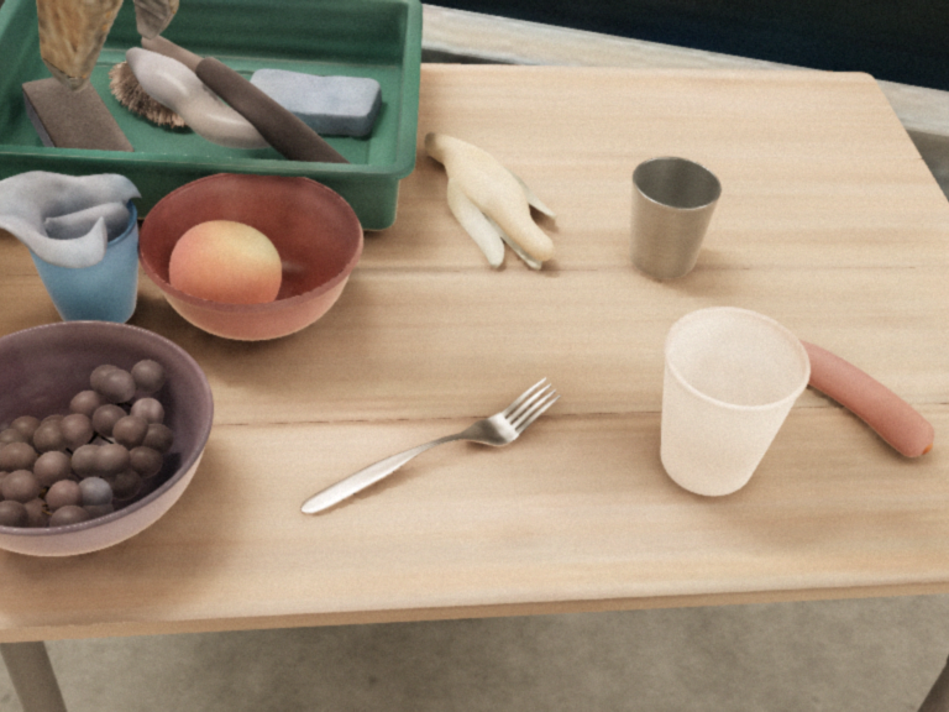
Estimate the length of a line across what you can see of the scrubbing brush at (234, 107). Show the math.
True size ≈ 5.6 cm
Edge pixels: (218, 145), (246, 79)
Apparent size = sqrt((246 - 218)^2 + (145 - 79)^2) = 72 px
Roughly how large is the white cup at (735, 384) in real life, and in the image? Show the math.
True size ≈ 11.6 cm
Edge pixels: (732, 491), (738, 307)
Apparent size = sqrt((738 - 732)^2 + (491 - 307)^2) = 184 px
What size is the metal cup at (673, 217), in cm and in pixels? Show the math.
True size ≈ 9.2 cm
Edge pixels: (667, 279), (679, 157)
Apparent size = sqrt((679 - 667)^2 + (279 - 157)^2) = 123 px
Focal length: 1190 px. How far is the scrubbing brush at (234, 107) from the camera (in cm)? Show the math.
Depth = focal length * true size / apparent size = 1190 * 5.6 / 72 = 92.6 cm
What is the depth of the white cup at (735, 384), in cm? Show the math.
Depth = focal length * true size / apparent size = 1190 * 11.6 / 184 = 75.0 cm
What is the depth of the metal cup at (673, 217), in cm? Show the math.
Depth = focal length * true size / apparent size = 1190 * 9.2 / 123 = 89.0 cm
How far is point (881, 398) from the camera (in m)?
0.80
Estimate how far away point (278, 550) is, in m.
0.70
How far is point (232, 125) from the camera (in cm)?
92.9
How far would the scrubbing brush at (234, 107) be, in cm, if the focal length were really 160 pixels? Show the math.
Depth = focal length * true size / apparent size = 160 * 5.6 / 72 = 12.4 cm
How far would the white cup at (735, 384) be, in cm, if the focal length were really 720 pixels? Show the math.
Depth = focal length * true size / apparent size = 720 * 11.6 / 184 = 45.4 cm
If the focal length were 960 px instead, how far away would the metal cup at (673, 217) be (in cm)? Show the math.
Depth = focal length * true size / apparent size = 960 * 9.2 / 123 = 71.8 cm
